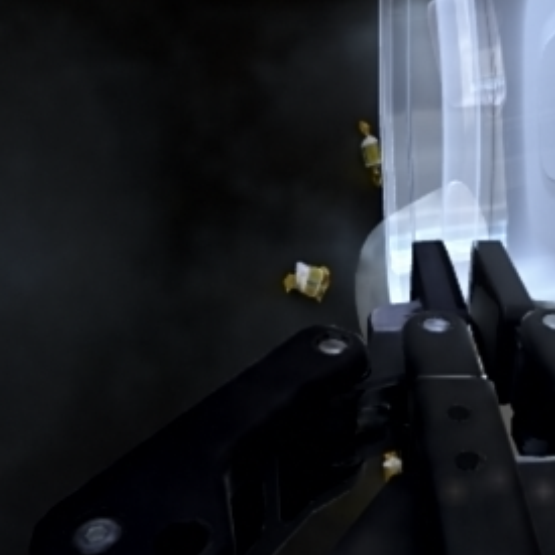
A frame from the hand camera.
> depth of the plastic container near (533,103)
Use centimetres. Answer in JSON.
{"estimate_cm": 16.3}
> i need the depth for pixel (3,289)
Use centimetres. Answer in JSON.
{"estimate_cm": 25.3}
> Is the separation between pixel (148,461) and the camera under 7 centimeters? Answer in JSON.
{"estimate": false}
